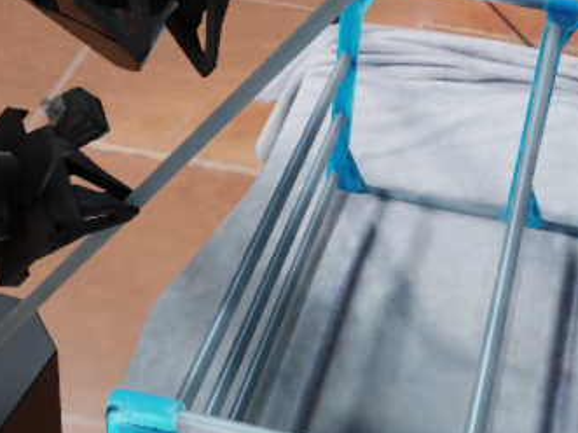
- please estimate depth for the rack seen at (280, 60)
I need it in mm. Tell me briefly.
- I'd estimate 776 mm.
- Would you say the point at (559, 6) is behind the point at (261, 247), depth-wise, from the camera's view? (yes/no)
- Yes.
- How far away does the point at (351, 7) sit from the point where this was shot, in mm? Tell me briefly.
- It's roughly 1137 mm from the lens.
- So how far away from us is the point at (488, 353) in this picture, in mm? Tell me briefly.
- Close to 750 mm.
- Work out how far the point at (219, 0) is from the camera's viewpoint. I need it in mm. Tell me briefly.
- The point at (219, 0) sits about 872 mm away.
